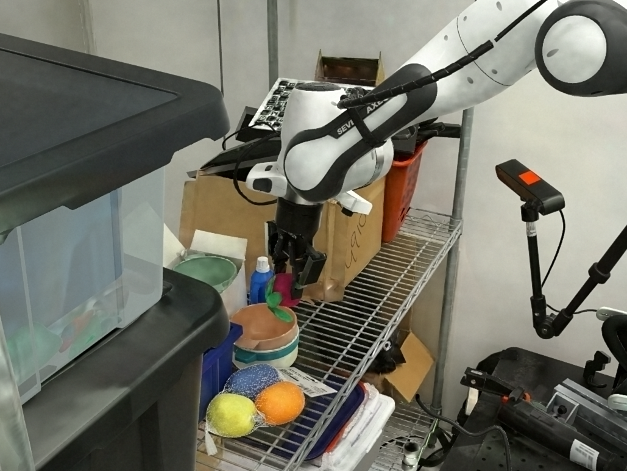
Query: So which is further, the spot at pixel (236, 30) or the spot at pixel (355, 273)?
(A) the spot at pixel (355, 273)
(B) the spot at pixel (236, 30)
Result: B
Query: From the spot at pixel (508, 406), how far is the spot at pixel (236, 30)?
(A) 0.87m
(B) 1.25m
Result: B
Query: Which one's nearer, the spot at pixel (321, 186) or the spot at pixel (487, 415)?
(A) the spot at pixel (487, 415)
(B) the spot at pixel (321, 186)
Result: B
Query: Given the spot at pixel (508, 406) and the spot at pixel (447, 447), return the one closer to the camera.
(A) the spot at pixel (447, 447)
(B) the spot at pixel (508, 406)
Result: B
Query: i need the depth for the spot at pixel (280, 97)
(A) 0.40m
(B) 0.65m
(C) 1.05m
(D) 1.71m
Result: D
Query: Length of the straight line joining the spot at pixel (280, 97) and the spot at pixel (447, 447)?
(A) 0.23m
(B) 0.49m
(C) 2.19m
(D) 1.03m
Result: D
